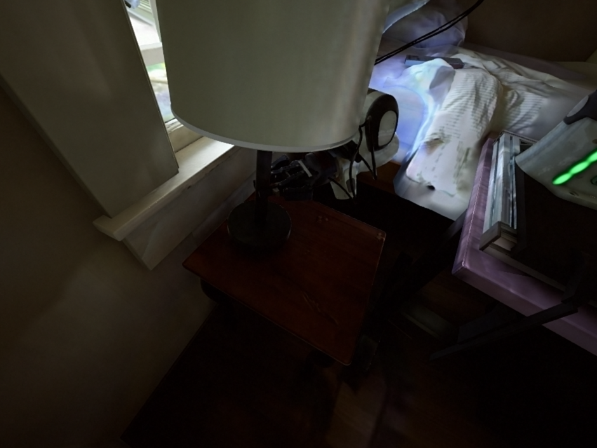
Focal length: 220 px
- In this image, is the spot at (514, 237) over 80 cm away from the camera?
- no
- Depth of the white table lamp at pixel (285, 79) from the viewer, in centimeters? No need to be exact. Use a full sentence.
- The depth of the white table lamp at pixel (285, 79) is 20 cm.
- How far does the spot at (404, 74) lie from the point of view of this shot, in centimeters? No need to be exact. Use a full sentence.
- The spot at (404, 74) appears at a camera distance of 74 cm.
- i need the depth for the spot at (290, 237)
[centimeters] No need to be exact. Use a full sentence.
- The z-distance from the camera to the spot at (290, 237) is 59 cm.
- Quick sanity check: the spot at (23, 434) more than 20 cm out from the camera?
- yes
- Which is closer to the camera if you compare the spot at (380, 393) and the spot at (474, 232)? Use a full sentence.
- Comparing the spot at (380, 393) with the spot at (474, 232), the nearer to the camera is the spot at (474, 232).
- Kindly provide the distance between the spot at (380, 393) and the white table lamp at pixel (285, 79). [centimeters] No need to be exact. Use a full sentence.
- The distance from the spot at (380, 393) to the white table lamp at pixel (285, 79) is 102 cm.
- please estimate depth for the spot at (564, 441)
[centimeters] No need to be exact. Use a full sentence.
- The depth at the spot at (564, 441) is 61 cm.
